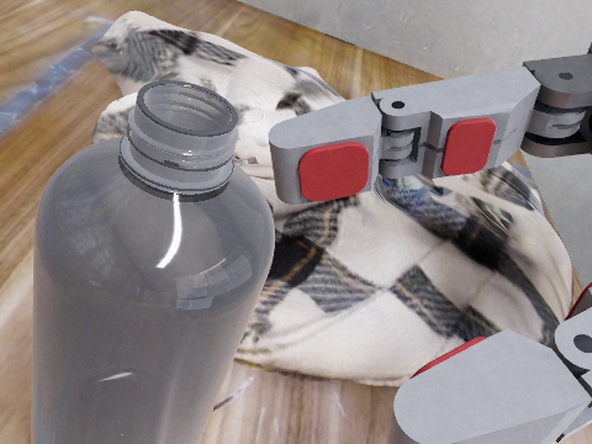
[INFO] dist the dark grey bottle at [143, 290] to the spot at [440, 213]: 33.9 centimetres
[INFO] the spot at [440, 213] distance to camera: 42.2 centimetres
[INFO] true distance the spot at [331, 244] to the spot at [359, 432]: 11.7 centimetres
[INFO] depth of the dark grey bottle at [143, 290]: 12.1 centimetres
